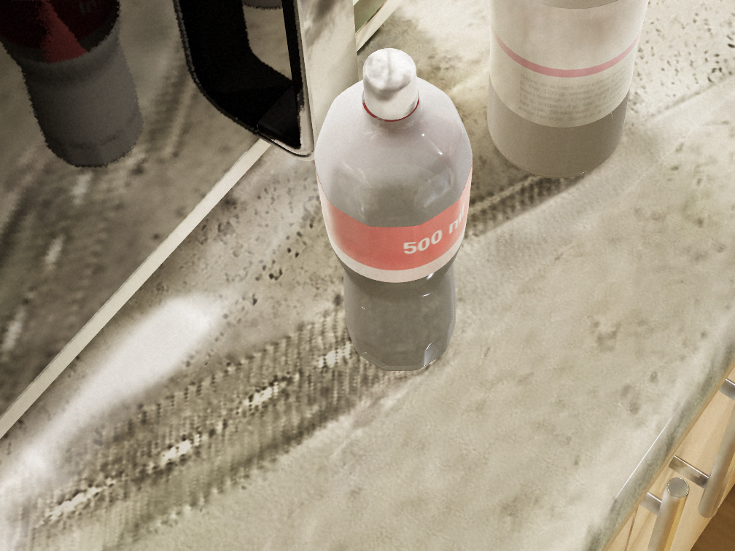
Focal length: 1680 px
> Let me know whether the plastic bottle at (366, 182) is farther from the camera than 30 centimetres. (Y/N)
Y.
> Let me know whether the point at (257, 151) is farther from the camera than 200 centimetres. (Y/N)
N.
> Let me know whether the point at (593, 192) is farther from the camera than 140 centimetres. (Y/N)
N.
